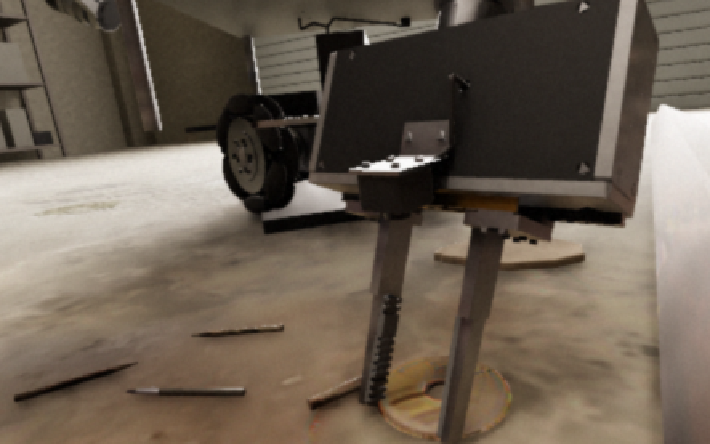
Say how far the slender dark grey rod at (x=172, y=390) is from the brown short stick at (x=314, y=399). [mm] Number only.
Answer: 89
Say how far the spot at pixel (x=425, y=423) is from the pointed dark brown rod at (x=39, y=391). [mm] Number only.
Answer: 235
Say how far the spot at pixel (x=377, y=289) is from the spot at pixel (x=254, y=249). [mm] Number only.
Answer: 353
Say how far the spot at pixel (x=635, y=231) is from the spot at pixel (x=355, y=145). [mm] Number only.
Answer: 372
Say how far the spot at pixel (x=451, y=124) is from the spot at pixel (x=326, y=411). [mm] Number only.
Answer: 158
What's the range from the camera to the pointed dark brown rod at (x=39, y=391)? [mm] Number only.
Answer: 286
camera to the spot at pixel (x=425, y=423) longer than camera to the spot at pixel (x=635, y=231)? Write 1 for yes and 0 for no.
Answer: 0
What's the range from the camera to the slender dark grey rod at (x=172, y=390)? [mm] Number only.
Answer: 266
